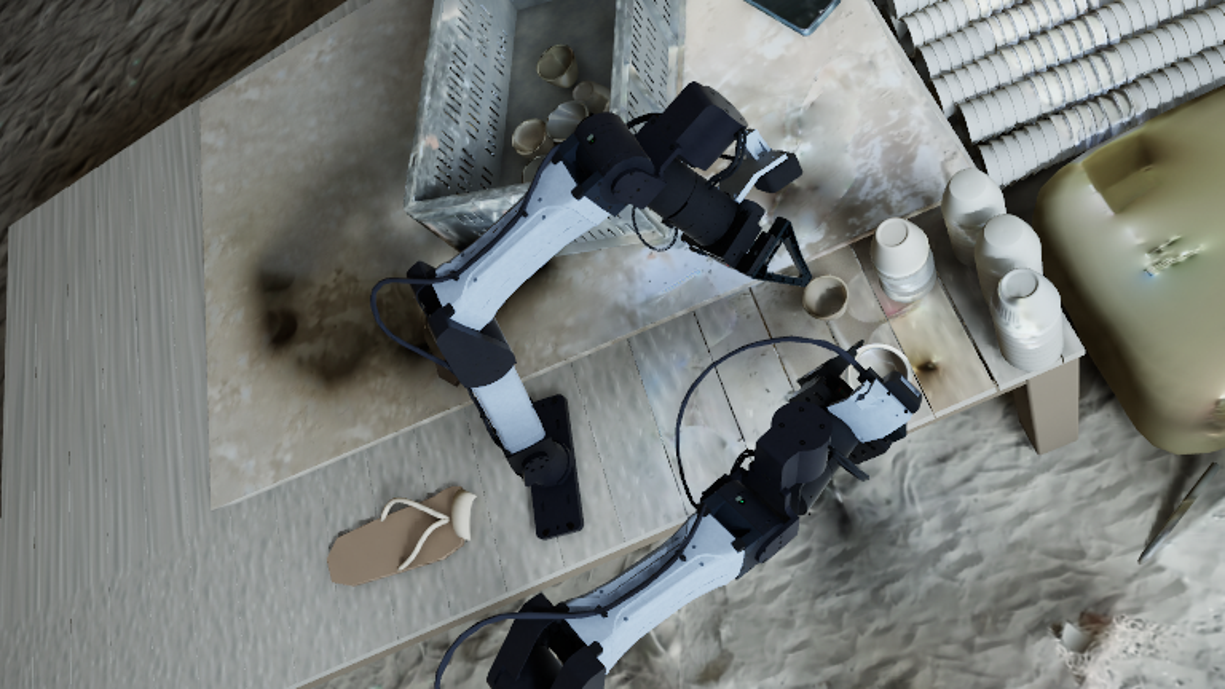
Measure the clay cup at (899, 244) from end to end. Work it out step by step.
Physical size ≈ 7.0 cm
Opposite edges: (899, 218), (899, 277)
Size in pixels = 277 − 218 = 59 px
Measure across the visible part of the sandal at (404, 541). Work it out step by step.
Physical size ≈ 10.7 cm
Opposite edges: (392, 498), (412, 569)
Size in pixels = √((412 − 392)² + (569 − 498)²) = 74 px
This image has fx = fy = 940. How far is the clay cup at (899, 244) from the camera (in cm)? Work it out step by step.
Depth = focal length × physical size / size in pixels = 940 × 7.0 / 59 = 111.5 cm
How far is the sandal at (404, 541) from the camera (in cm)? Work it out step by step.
Depth = focal length × physical size / size in pixels = 940 × 10.7 / 74 = 135.9 cm
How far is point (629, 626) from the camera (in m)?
0.816
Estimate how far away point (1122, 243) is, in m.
1.303
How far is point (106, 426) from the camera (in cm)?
177.0
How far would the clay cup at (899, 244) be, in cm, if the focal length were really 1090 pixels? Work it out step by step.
Depth = focal length × physical size / size in pixels = 1090 × 7.0 / 59 = 129.3 cm
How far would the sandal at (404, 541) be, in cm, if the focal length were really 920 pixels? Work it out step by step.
Depth = focal length × physical size / size in pixels = 920 × 10.7 / 74 = 133.0 cm
